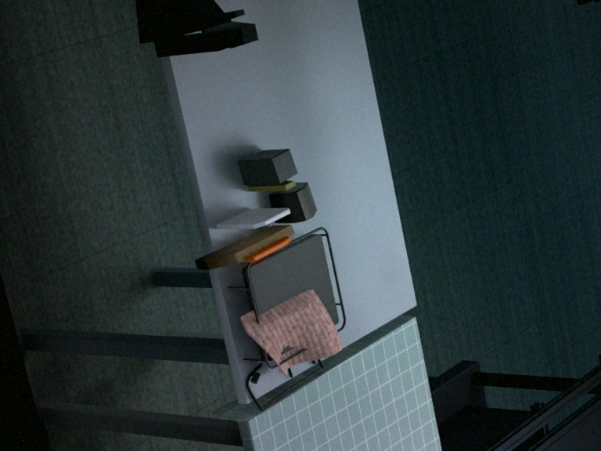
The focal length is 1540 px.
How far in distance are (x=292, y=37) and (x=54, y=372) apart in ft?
3.431

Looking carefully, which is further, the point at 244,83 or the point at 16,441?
the point at 16,441

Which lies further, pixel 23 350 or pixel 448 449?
pixel 448 449

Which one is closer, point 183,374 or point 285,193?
point 285,193

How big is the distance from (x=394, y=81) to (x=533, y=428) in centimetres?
127.7

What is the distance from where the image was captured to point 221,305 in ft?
9.989

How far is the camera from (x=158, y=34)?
2.857 metres

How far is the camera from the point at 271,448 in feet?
10.265

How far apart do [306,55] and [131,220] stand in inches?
33.05

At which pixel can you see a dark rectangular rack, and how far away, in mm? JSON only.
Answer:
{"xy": [307, 260], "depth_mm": 3135}

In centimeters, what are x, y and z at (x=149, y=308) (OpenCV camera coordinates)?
(-38.1, 21.1, 389.9)

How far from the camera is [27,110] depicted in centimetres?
361.3

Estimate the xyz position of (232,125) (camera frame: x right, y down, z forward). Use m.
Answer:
(-0.134, -0.198, 3.055)

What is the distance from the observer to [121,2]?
383.4cm

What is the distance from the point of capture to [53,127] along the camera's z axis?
367.0cm

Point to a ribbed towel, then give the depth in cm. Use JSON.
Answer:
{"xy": [292, 315], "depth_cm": 307.4}

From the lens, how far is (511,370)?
5.125 metres

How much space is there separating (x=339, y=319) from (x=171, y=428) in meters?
0.430

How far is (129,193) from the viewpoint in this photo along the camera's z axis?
3850 millimetres
